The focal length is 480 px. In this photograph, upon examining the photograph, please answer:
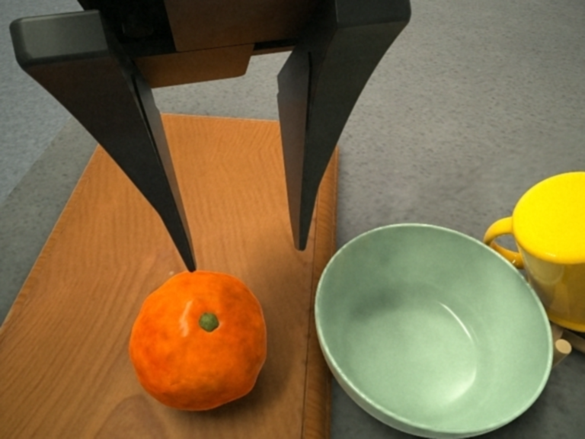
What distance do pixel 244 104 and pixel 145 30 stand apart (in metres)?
0.36

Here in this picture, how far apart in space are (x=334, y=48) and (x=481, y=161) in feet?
1.21

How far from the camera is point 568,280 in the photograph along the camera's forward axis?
26.5 cm

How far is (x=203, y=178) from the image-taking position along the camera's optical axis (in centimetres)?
40.9

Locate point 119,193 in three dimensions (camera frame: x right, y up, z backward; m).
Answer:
(-0.142, 0.021, -0.395)

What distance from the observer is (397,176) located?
1.446 ft

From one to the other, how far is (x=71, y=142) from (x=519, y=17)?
0.58 metres

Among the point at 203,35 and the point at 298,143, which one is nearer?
the point at 203,35

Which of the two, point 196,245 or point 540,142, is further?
point 540,142

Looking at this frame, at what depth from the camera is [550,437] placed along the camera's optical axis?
0.960ft

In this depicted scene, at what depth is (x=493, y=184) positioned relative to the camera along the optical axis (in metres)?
0.44

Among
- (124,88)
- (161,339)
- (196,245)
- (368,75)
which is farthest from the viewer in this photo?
(196,245)

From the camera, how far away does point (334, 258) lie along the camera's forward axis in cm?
30.7

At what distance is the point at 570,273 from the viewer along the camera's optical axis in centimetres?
26.0

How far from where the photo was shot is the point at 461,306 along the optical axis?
0.34 meters

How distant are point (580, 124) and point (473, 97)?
110mm

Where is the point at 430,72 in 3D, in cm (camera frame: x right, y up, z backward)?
(15.9, 16.9, -55.5)
